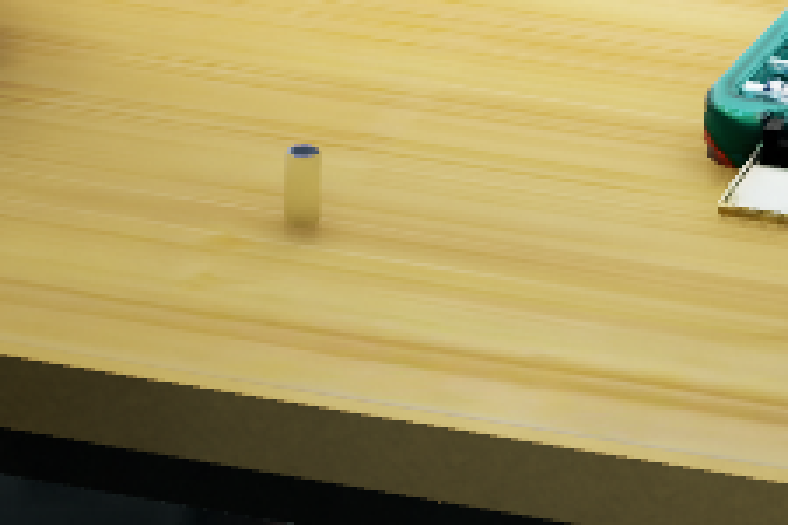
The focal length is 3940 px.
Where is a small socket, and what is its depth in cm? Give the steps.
Location: (299, 215)
Endpoints: (302, 144), (302, 227)
Size in the image = 227 − 144 = 83 px
Actual size ≈ 2.8 cm
Depth = focal length × actual size ÷ size in the image = 3940 × 2.8 ÷ 83 = 132.9 cm
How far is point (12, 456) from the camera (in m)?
1.266
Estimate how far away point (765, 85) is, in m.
1.386
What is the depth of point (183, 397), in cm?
119.6
